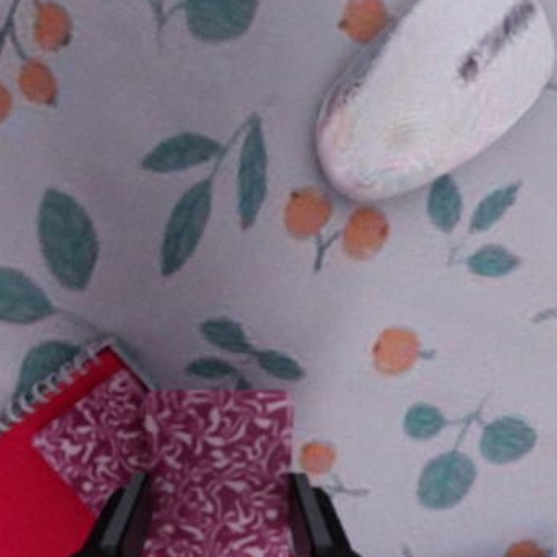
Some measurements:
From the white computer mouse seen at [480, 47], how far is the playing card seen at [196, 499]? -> ~199 millimeters.
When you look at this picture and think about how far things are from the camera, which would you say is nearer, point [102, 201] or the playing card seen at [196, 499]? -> The playing card seen at [196, 499].
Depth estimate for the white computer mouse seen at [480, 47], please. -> ~141 millimeters.
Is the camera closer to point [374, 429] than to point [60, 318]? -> No.
